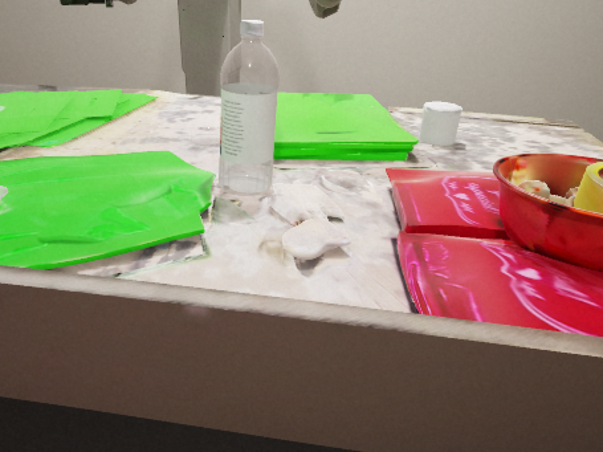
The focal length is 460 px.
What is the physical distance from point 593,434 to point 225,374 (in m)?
0.249

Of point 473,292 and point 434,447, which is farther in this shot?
point 473,292

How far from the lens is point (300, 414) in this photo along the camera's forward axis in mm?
333

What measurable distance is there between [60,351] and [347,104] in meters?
0.906

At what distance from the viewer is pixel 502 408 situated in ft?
1.011

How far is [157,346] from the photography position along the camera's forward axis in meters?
0.322

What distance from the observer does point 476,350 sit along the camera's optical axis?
290 mm

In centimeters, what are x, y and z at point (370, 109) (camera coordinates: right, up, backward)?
(15.9, 27.0, -107.2)

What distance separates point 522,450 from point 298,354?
17.1 cm

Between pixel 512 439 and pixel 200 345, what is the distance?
22.2 cm

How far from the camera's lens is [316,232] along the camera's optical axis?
55.5cm

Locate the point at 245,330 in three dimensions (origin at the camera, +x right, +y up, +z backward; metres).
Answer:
(-0.036, -0.069, -0.305)

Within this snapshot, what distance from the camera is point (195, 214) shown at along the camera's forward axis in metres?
0.592

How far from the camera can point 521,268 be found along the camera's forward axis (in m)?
0.459

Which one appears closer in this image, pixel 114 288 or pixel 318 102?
pixel 114 288

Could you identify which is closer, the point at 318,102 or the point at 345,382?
the point at 345,382

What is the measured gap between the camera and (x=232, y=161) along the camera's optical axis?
673 mm
